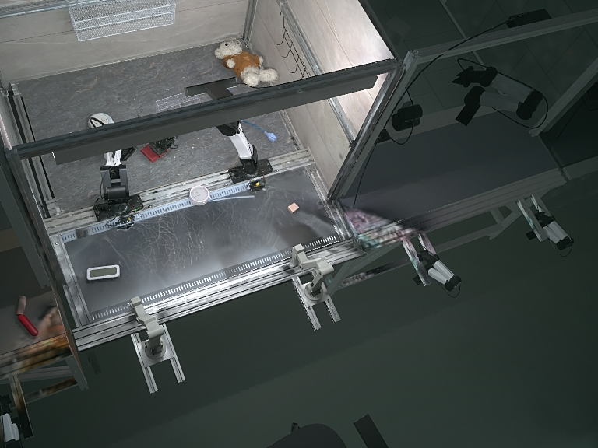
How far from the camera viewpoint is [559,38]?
3.026m

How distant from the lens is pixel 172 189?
9.113 ft

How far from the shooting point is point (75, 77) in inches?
115.38

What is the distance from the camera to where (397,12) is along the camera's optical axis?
354.7 centimetres

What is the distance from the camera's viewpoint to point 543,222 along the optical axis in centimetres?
313.0

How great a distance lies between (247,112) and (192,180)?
0.974m

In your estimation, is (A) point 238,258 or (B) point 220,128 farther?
(A) point 238,258

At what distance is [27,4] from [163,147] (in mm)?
778

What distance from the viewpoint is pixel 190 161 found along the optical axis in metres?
2.857

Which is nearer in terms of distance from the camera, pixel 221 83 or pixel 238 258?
pixel 221 83

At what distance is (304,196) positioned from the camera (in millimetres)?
2892

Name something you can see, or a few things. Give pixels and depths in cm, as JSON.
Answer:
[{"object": "white wire basket", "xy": [74, 23], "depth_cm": 257.8}, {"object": "bent red rod", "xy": [22, 308], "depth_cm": 239.5}, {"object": "white teddy bear", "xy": [249, 67], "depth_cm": 304.0}]

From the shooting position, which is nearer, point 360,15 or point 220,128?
point 360,15

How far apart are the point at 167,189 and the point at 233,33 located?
0.973m

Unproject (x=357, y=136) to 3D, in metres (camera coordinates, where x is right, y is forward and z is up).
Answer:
(0.227, 2.456, 0.343)

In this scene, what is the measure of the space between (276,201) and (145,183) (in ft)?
1.912

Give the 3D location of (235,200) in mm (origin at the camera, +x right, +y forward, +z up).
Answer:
(-285, 2812, 107)

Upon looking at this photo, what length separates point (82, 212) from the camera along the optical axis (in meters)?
2.655
